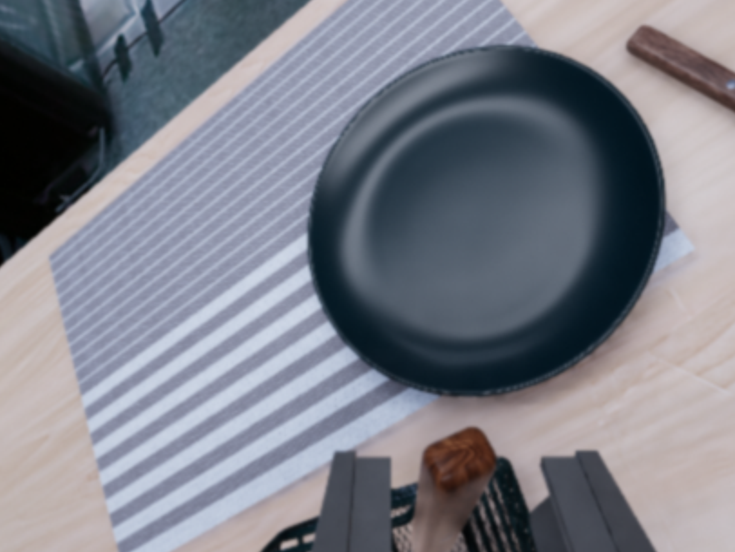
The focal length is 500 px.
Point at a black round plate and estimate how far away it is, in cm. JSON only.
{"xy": [536, 252], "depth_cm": 29.1}
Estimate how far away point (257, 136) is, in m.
0.40
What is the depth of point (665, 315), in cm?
26.9
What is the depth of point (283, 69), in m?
0.41
